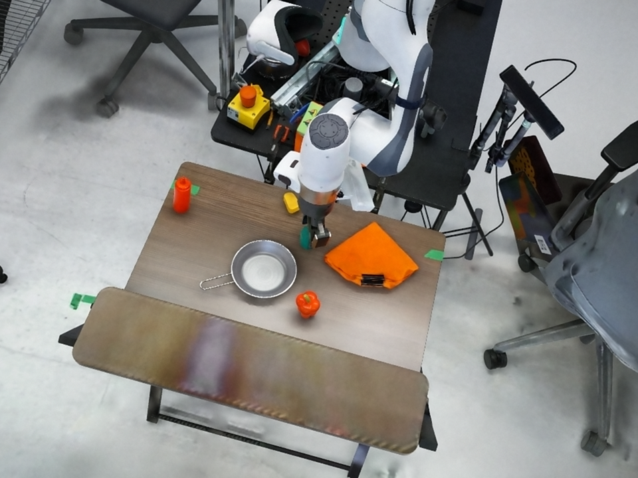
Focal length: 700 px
- Tell me the distance from the camera to the white headset near (293, 19). Report lengths in m. Format: JSON
- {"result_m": 1.77}
- Compute the depth of the silver metal pan near (275, 266) in camera coordinates. Report lengths in m. Format: JSON
- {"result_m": 1.51}
- please estimate depth for the orange folded cloth near (379, 255)
Report lengths in m. Format: JSON
- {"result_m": 1.53}
- Length of the straight line joining the white headset near (293, 19) and the emergency stop button near (250, 108)? Report lengths in m. Format: JSON
- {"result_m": 0.30}
- I need to know which is nearer the camera, point (129, 280) or point (477, 40). Format: JSON
- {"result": "point (129, 280)"}
- Which one's further back, point (248, 139) or point (107, 19)? Format: JSON
- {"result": "point (107, 19)"}
